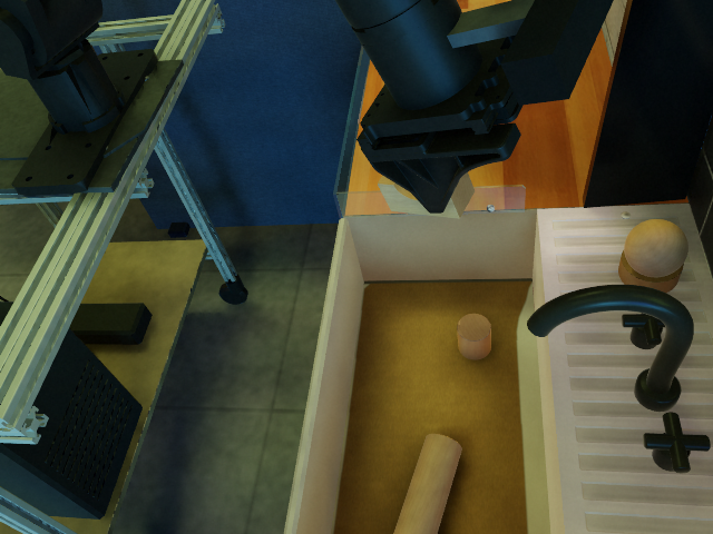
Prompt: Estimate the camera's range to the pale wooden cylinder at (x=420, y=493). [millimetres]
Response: 451 millimetres.

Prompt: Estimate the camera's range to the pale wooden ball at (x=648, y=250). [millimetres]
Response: 424 millimetres.

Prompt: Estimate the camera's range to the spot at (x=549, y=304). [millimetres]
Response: 343 millimetres.

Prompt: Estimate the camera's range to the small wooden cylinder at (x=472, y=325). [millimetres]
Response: 531 millimetres.

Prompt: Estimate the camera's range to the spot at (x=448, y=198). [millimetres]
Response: 432 millimetres.

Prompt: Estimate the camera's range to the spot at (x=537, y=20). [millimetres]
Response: 296 millimetres.

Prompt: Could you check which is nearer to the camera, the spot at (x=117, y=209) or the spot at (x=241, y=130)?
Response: The spot at (x=117, y=209).

